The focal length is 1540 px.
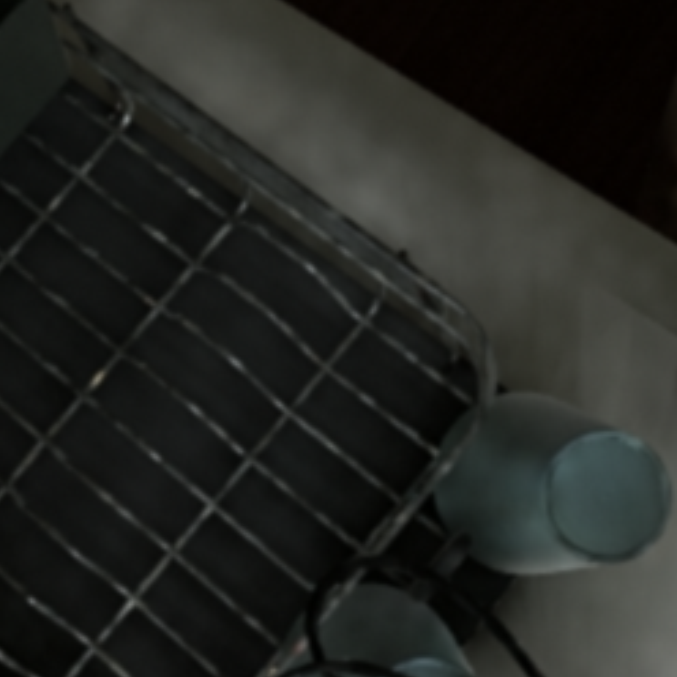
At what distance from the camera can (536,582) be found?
2.630 feet

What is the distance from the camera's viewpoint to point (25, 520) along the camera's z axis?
0.810 meters

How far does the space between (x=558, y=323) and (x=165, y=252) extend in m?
0.216

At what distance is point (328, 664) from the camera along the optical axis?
1.934 feet

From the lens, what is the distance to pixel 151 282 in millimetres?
839

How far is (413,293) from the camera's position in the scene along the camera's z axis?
0.782m

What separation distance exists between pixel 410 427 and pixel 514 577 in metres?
0.091

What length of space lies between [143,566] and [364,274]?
20.0 cm

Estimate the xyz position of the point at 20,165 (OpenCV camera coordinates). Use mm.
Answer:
(-181, -99, 865)

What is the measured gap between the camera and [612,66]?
1847mm

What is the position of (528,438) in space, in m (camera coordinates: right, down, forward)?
(0.082, 0.043, 0.684)

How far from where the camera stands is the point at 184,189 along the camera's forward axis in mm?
847

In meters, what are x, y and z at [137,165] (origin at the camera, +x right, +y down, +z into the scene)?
(-0.112, -0.097, 0.856)

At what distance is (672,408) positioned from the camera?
819mm

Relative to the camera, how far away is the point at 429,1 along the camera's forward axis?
1.892m

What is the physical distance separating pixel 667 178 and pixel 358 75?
198 millimetres
